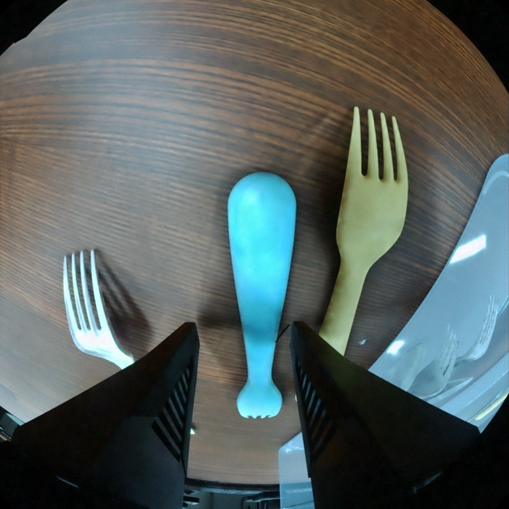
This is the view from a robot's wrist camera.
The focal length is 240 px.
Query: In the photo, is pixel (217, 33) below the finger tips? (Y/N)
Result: N
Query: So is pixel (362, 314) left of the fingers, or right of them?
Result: right
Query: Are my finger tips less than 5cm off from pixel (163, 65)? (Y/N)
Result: N
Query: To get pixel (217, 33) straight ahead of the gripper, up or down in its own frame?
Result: up
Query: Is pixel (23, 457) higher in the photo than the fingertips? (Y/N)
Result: N
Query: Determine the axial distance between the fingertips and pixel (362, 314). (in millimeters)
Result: 6mm
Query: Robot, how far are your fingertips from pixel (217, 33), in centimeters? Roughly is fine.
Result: 11cm
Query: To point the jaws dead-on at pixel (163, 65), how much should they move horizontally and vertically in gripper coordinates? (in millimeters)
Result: left by 25mm; up by 103mm
